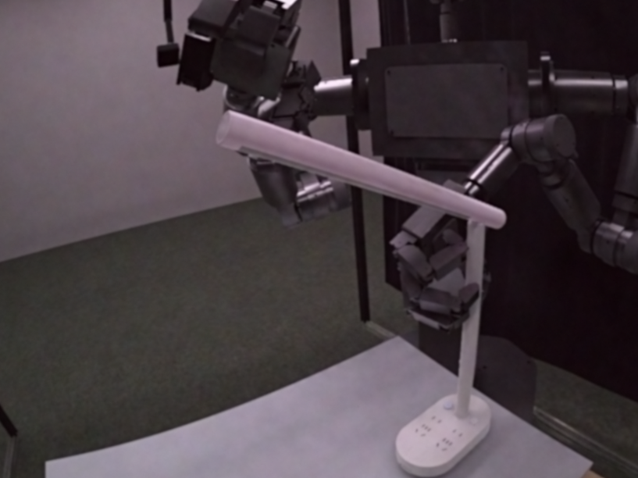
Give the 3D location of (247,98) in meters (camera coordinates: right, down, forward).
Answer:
(-0.088, -0.166, 0.437)

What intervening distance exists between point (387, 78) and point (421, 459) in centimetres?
66.5

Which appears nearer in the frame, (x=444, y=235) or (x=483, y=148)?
(x=444, y=235)

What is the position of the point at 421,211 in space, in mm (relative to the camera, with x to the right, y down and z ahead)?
(132, -35, 485)

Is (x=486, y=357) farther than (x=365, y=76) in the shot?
Yes

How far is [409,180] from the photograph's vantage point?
340mm

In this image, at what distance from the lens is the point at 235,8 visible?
0.222m

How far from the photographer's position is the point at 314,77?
0.409 meters

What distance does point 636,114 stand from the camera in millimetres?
479

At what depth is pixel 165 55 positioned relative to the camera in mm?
590

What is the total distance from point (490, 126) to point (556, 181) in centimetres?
16.9

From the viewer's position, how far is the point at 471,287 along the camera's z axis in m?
0.435

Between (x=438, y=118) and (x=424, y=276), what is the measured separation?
0.375 metres

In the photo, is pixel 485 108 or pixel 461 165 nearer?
pixel 485 108

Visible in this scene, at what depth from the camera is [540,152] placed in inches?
19.24

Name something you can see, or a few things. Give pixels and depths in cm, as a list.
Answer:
- white desk lamp [446,421]: 54.4 cm

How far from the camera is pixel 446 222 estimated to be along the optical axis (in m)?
0.484

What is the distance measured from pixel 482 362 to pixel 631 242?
2.284 ft
